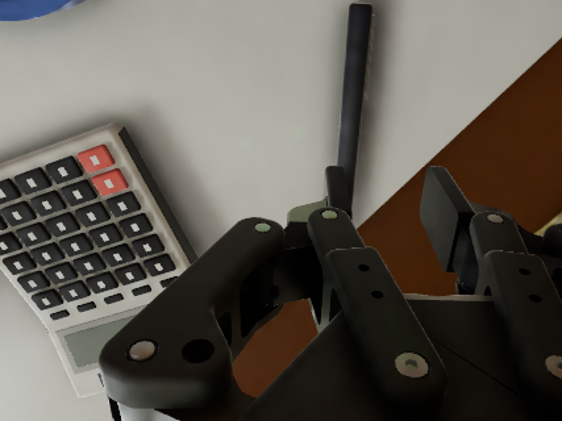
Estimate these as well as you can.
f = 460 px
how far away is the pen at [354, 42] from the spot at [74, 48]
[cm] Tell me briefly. Roughly 12.2 cm.
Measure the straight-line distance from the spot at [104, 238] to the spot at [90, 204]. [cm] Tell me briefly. That's roughly 1.9 cm.
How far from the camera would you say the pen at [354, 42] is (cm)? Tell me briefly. The depth is 19.2 cm.
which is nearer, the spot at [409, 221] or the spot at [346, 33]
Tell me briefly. The spot at [346, 33] is closest.
